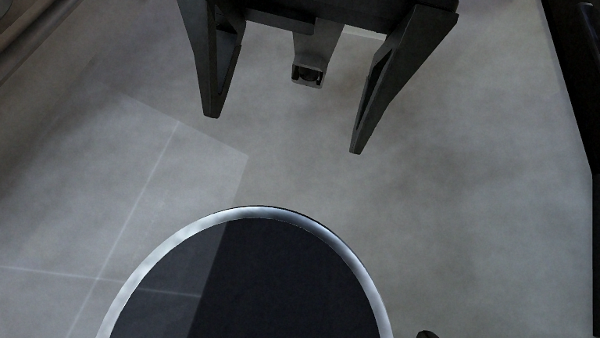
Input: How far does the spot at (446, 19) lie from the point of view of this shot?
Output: About 4.0 inches.
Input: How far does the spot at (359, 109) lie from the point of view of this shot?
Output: About 6.0 inches.
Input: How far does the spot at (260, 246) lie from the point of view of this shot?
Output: About 2.2 inches.
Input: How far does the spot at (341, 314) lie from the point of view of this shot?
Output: About 2.0 inches.
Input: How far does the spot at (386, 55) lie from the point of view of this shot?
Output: About 5.2 inches.
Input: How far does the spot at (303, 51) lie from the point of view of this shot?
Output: About 8.2 inches.
